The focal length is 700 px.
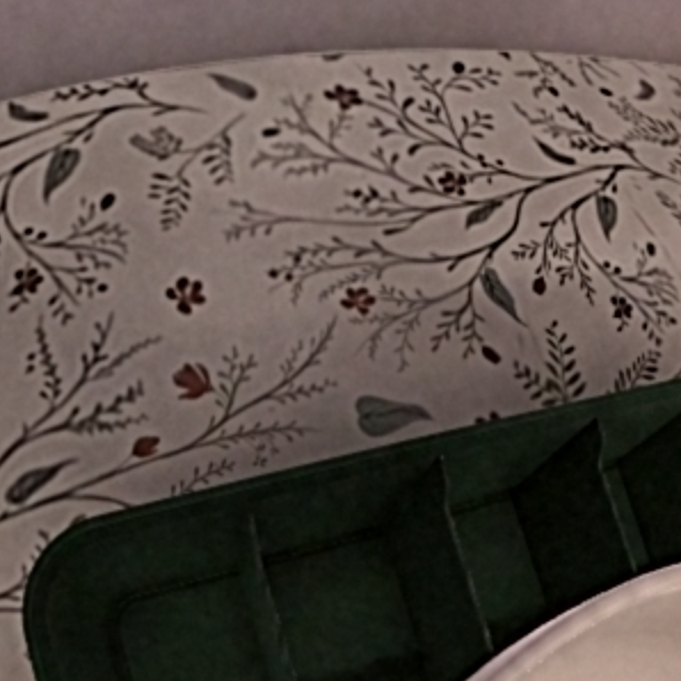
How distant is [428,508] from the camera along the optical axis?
21.2 cm

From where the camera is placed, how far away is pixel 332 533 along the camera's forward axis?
9.86 inches

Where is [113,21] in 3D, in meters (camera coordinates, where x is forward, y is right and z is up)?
(0.313, -0.112, 0.162)

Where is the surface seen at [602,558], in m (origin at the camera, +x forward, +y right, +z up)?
(0.220, 0.091, -0.073)

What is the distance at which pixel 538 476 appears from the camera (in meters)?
0.26

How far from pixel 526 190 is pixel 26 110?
0.864 feet

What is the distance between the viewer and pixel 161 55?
1.133ft

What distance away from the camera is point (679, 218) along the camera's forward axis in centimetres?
38.2

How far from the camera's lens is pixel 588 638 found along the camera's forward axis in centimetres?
10.5

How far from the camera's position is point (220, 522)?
19.0 cm

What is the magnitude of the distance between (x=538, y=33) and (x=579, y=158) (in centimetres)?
9.9

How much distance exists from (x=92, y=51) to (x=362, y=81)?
144 millimetres

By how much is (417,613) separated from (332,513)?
56mm

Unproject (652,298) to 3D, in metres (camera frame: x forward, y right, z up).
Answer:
(0.349, 0.165, 0.028)

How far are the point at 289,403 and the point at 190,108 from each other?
6.58 inches

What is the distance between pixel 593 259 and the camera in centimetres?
35.0

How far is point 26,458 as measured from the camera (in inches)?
9.90
